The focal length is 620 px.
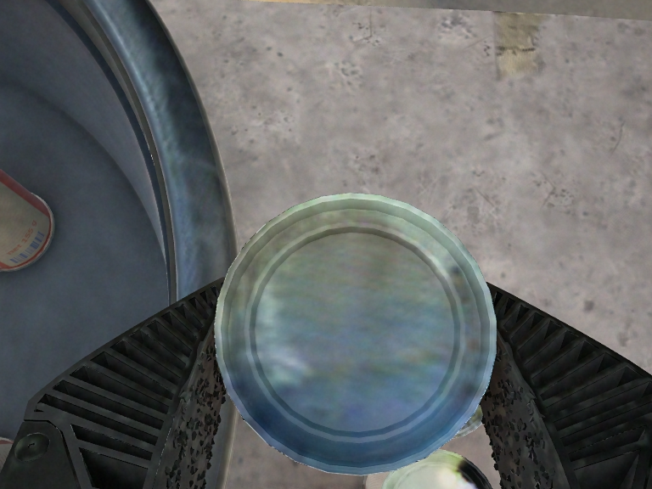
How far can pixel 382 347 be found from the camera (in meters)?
0.113

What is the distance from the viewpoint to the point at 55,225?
37.2 cm

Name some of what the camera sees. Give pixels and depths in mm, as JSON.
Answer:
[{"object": "small can", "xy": [306, 335], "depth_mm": 114}]

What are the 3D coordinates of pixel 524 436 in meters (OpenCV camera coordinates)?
(0.035, 0.034, 0.108)

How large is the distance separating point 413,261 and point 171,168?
0.135 m

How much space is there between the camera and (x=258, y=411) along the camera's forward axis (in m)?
0.110

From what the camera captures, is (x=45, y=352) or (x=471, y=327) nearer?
(x=471, y=327)

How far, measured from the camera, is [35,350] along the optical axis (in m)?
0.352

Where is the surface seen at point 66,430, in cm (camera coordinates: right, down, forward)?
(-4.2, 3.0, 10.0)

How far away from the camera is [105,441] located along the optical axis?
0.331 feet

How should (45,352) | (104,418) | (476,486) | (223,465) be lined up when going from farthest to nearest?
(45,352) → (476,486) → (223,465) → (104,418)

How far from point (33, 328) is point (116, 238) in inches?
2.73

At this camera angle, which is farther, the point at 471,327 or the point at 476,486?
the point at 476,486

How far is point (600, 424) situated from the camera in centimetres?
10.2

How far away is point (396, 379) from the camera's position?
11.2 centimetres

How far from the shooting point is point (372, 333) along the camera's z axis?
0.114 m

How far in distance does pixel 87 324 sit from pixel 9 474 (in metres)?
0.278
